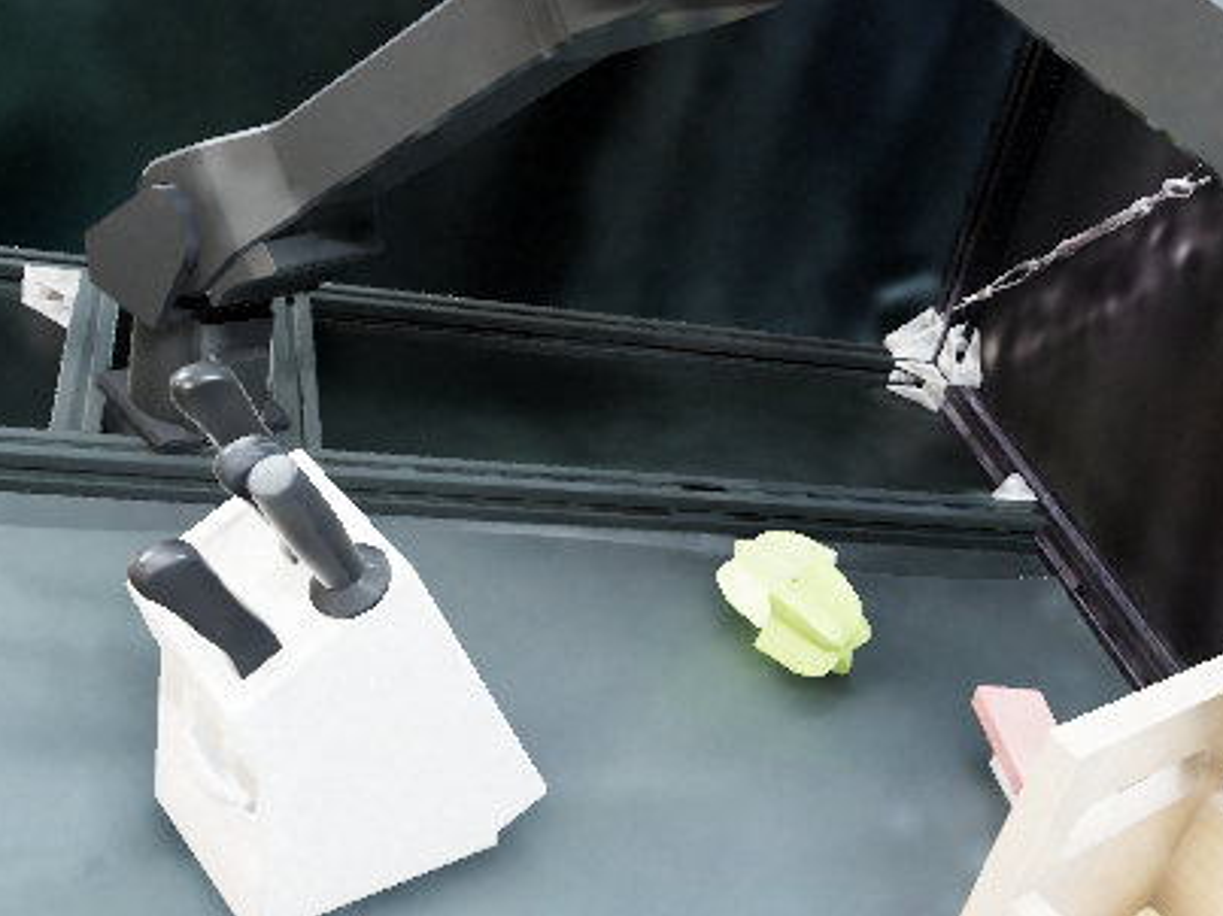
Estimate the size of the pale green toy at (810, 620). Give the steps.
Actual size ≈ 7.2 cm
Endpoints: (756, 537), (844, 672)
Apparent size = √((844 − 756)² + (672 − 537)²) = 161 px
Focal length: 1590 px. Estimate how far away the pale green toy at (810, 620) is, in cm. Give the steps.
Depth = focal length × actual size ÷ apparent size = 1590 × 7.2 ÷ 161 = 71.1 cm
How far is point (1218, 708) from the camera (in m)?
0.497
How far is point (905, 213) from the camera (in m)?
0.925
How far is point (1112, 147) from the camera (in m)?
0.836
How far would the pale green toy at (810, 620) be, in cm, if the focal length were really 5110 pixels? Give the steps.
Depth = focal length × actual size ÷ apparent size = 5110 × 7.2 ÷ 161 = 228.5 cm
